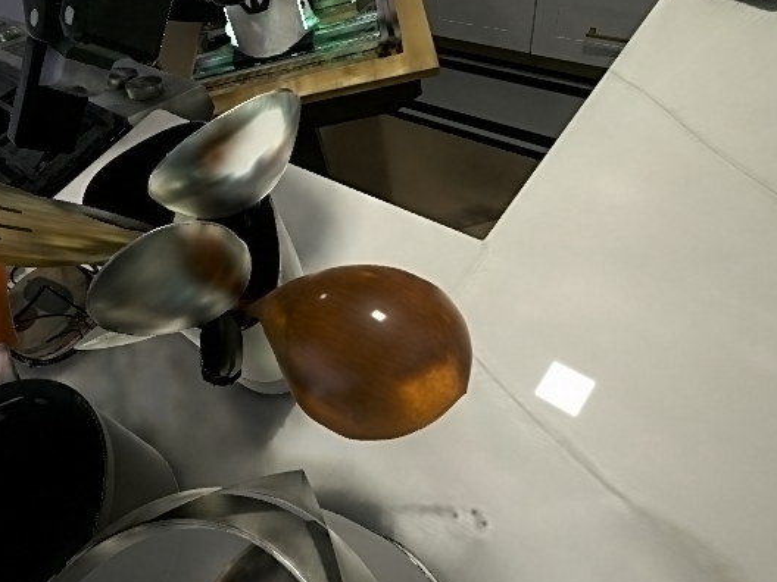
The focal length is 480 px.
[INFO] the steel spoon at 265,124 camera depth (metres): 0.184
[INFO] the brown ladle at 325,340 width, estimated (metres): 0.075
